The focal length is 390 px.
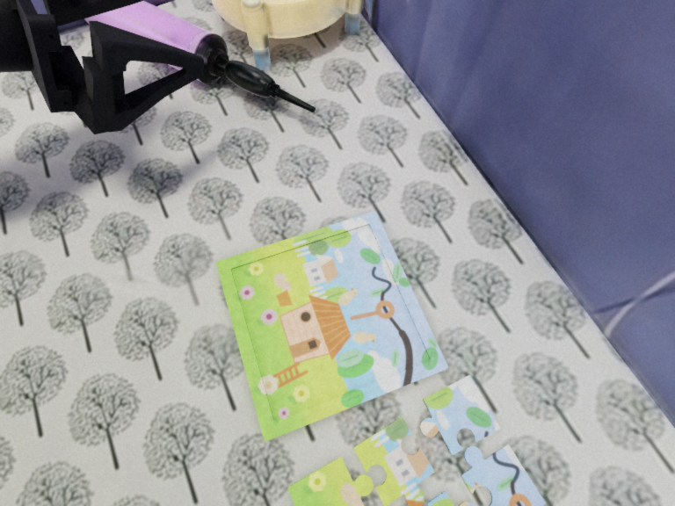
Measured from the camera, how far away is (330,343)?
310 millimetres

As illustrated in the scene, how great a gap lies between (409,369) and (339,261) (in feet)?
0.342

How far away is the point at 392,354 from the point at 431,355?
3.0 centimetres

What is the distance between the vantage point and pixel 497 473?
0.908 ft

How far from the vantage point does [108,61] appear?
231 mm

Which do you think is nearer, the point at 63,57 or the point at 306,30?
the point at 63,57

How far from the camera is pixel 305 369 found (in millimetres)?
302

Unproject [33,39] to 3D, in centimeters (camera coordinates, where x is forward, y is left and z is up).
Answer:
(22.1, 17.1, 12.0)

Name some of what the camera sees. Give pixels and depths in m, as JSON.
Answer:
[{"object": "puzzle board", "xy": [323, 316], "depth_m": 0.318}]

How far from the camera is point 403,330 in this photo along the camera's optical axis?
0.315m

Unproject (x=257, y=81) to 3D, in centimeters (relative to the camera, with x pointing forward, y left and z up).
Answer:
(37.5, 7.7, 16.4)

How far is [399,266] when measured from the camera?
0.335 m

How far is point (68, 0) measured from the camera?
302mm

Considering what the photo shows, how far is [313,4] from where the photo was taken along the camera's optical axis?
1.230 ft

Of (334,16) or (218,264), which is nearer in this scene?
(218,264)

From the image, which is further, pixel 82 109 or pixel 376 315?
pixel 376 315

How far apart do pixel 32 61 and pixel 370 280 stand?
278 mm

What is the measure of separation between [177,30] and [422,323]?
14.10 inches
